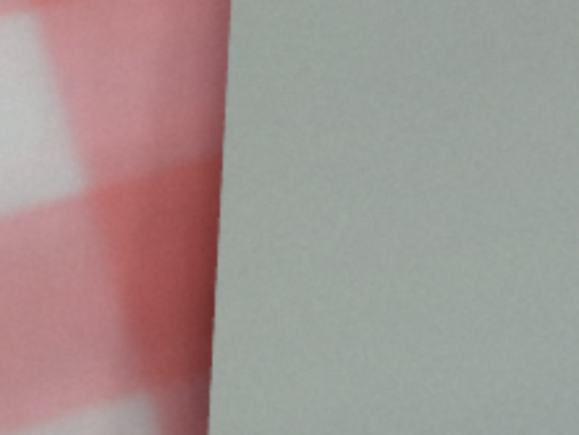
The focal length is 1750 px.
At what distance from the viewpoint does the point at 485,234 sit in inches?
7.70

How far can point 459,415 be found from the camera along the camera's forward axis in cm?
18.6

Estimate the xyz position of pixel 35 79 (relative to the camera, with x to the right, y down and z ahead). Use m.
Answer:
(-0.030, -0.017, 0.212)

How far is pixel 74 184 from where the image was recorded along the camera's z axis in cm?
20.6

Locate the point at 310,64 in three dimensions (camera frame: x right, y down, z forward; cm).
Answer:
(0.2, -1.8, 20.6)

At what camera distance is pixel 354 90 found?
20.4 centimetres

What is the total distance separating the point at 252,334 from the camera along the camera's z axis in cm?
19.0

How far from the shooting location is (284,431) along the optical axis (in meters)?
0.185

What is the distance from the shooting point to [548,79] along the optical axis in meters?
0.205

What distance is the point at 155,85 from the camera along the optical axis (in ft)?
0.693

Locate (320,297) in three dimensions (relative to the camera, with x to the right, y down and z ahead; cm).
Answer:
(0.3, 0.9, 19.2)

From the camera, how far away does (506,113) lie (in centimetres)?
20.3
